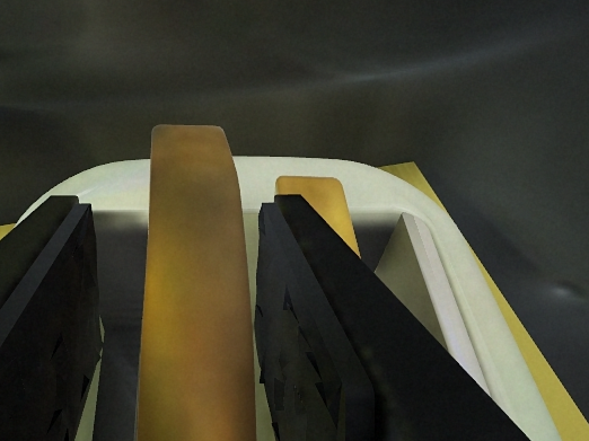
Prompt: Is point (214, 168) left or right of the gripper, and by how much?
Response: 0.006 m to the right.

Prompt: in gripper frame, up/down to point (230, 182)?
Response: Approximately 0.012 m up.

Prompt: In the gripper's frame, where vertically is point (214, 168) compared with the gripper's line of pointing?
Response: 0.013 m up in the wrist view.

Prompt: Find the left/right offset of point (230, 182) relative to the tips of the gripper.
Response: About 0.009 m to the right.

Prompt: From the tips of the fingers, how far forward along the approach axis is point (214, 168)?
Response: About 0.015 m along the axis.

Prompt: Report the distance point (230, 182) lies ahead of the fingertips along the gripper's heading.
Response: Looks like 0.011 m.

